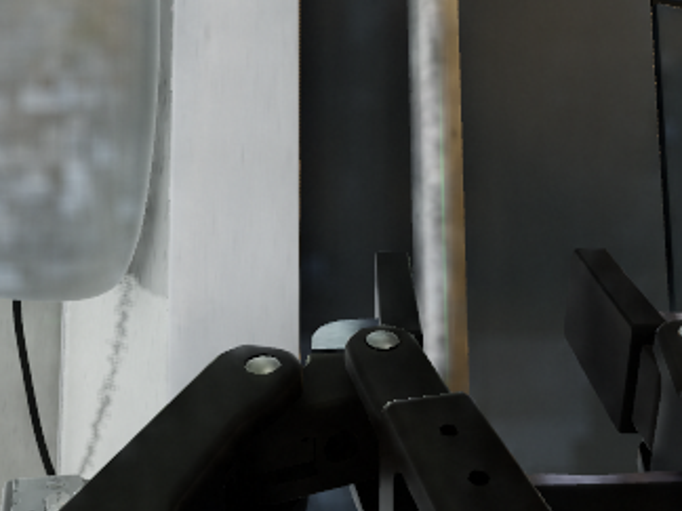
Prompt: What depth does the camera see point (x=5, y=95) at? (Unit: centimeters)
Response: 21.0 centimeters

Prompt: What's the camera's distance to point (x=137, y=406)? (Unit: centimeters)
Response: 25.7 centimeters

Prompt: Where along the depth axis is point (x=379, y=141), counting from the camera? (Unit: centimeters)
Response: 25.9 centimeters

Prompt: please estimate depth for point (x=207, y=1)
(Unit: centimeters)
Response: 21.9 centimeters

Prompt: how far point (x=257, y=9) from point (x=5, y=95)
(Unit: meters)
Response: 0.073 meters

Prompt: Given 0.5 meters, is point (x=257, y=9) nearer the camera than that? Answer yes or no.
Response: Yes

